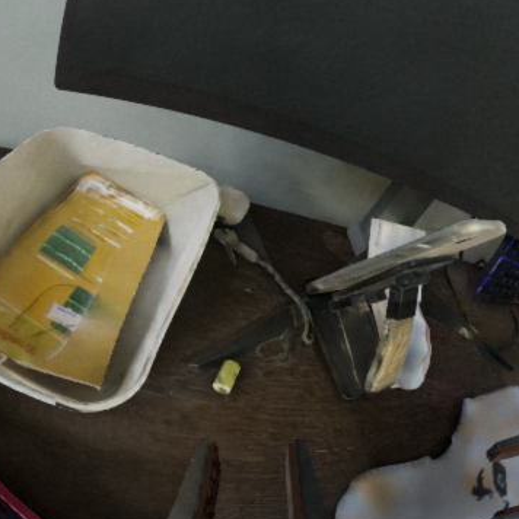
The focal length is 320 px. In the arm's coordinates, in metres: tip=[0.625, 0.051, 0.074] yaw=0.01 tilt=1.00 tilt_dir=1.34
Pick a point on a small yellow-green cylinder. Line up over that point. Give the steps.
Small yellow-green cylinder: pixel (223, 387)
Where the gripper would land: (212, 475)
Offset right in the picture ≈ 0.002 m
Offset up in the picture ≈ 0.062 m
Picture right, in the arm's axes = (cos(yaw), sin(yaw)) = (cos(0.01), sin(0.01)) = (1.000, 0.010)
Picture up, in the arm's axes = (-sin(yaw), cos(yaw)) = (-0.010, 1.000)
Move = offset right · picture right + offset up · picture up = 0.002 · (1.000, 0.010) + 0.062 · (-0.010, 1.000) = (0.001, 0.062) m
Goal = tip + move = (0.625, 0.051) + (0.001, 0.062) = (0.626, 0.113) m
Length of the move = √(0.001² + 0.062²) = 0.062 m
Lined up before the move (within 0.02 m)? 0.062 ≥ 0.02, so no
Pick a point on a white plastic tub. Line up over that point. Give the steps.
White plastic tub: pixel (50, 161)
Where the gripper would land: (212, 475)
Offset right in the picture ≈ -0.175 m
Offset up in the picture ≈ 0.181 m
Picture right, in the arm's axes = (cos(yaw), sin(yaw)) = (cos(0.01), sin(0.01)) = (1.000, 0.010)
Picture up, in the arm's axes = (-sin(yaw), cos(yaw)) = (-0.010, 1.000)
Move = offset right · picture right + offset up · picture up = -0.175 · (1.000, 0.010) + 0.181 · (-0.010, 1.000) = (-0.177, 0.179) m
Goal = tip + move = (0.625, 0.051) + (-0.177, 0.179) = (0.448, 0.230) m
Length of the move = √((-0.177)² + 0.179²) = 0.252 m
Lined up before the move (within 0.02 m)? 0.252 ≥ 0.02, so no
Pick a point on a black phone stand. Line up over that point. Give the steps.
Black phone stand: pixel (354, 336)
Where the gripper would land: (212, 475)
Offset right in the picture ≈ 0.114 m
Offset up in the picture ≈ 0.122 m
Picture right, in the arm's axes = (cos(yaw), sin(yaw)) = (cos(0.01), sin(0.01)) = (1.000, 0.010)
Picture up, in the arm's axes = (-sin(yaw), cos(yaw)) = (-0.010, 1.000)
Move = offset right · picture right + offset up · picture up = 0.114 · (1.000, 0.010) + 0.122 · (-0.010, 1.000) = (0.113, 0.123) m
Goal = tip + move = (0.625, 0.051) + (0.113, 0.123) = (0.738, 0.174) m
Length of the move = √(0.113² + 0.123²) = 0.167 m
Lined up before the move (within 0.02 m)? 0.167 ≥ 0.02, so no
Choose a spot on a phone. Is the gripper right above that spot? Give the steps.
Phone: pixel (347, 277)
Where the gripper would land: (212, 475)
Offset right in the picture ≈ 0.070 m
Offset up in the picture ≈ 0.129 m
Picture right, in the arm's axes = (cos(yaw), sin(yaw)) = (cos(0.01), sin(0.01)) = (1.000, 0.010)
Picture up, in the arm's axes = (-sin(yaw), cos(yaw)) = (-0.010, 1.000)
Move = offset right · picture right + offset up · picture up = 0.070 · (1.000, 0.010) + 0.129 · (-0.010, 1.000) = (0.069, 0.130) m
Goal = tip + move = (0.625, 0.051) + (0.069, 0.130) = (0.694, 0.181) m
Length of the move = √(0.069² + 0.130²) = 0.147 m
Lined up (within 0.02 m)? 0.147 ≥ 0.02, so no
